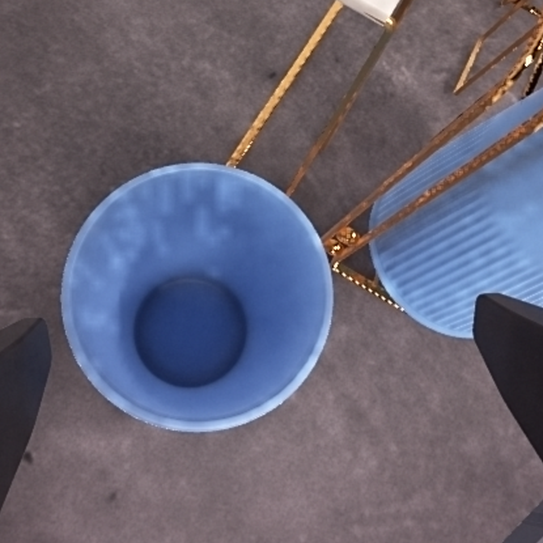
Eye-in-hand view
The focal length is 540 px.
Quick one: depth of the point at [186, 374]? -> About 0.262m
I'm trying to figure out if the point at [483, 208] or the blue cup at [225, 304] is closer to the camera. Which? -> The point at [483, 208]
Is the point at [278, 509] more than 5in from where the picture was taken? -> Yes
